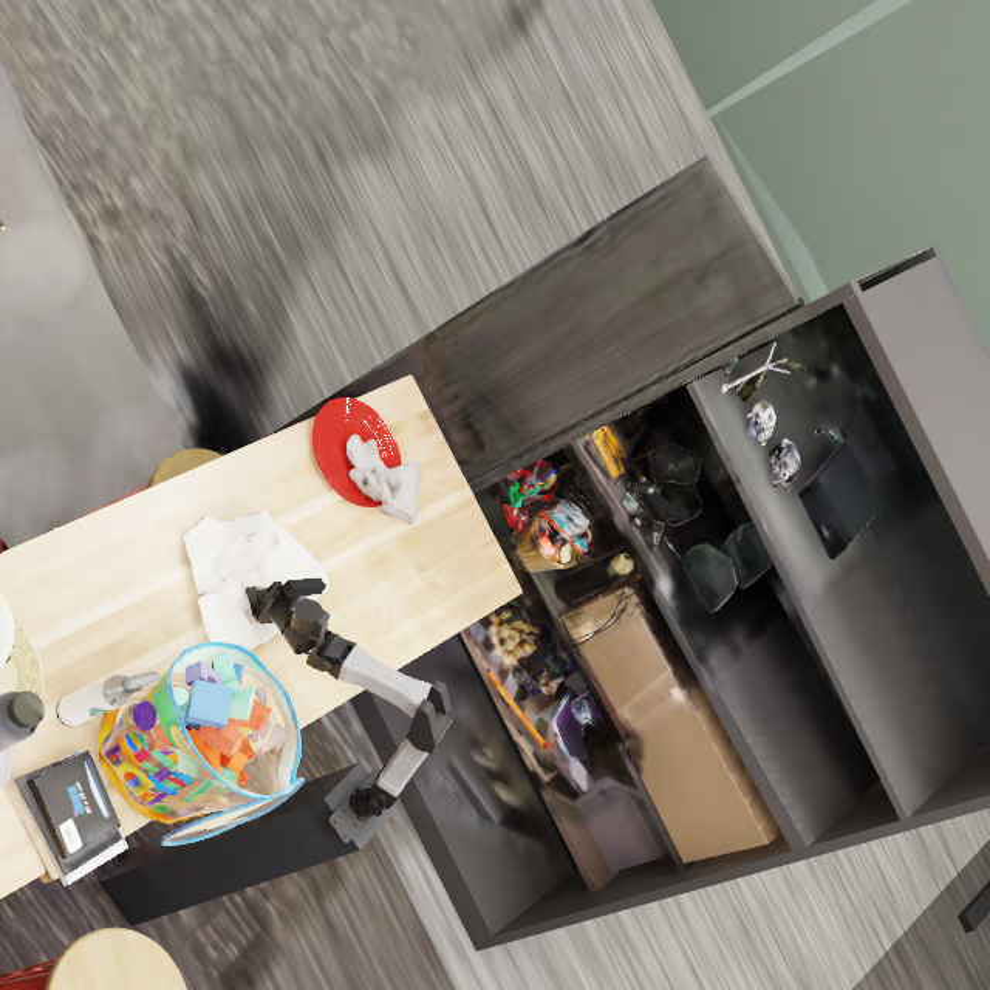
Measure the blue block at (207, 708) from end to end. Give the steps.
Actual size ≈ 7.9 cm
Opposite edges: (204, 725), (213, 683)
Size in the image = sqrt((213 - 204)^2 + (725 - 683)^2) = 43 px
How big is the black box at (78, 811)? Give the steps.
Actual size ≈ 15.8 cm
Opposite edges: (57, 764), (92, 841)
Size in the image = sqrt((92 - 57)^2 + (841 - 764)^2) = 85 px
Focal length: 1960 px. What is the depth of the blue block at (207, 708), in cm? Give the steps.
Distance from the camera = focal length * actual size / size in the image = 1960 * 7.9 / 43 = 360.1 cm
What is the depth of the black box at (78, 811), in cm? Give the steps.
Distance from the camera = focal length * actual size / size in the image = 1960 * 15.8 / 85 = 364.3 cm
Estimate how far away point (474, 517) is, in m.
4.714
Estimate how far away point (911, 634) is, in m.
4.903
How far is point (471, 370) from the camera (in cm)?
492.6
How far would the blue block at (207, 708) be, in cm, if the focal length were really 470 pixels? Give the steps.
Distance from the camera = focal length * actual size / size in the image = 470 * 7.9 / 43 = 86.3 cm
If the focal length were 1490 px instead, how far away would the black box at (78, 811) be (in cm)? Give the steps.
Distance from the camera = focal length * actual size / size in the image = 1490 * 15.8 / 85 = 277.0 cm
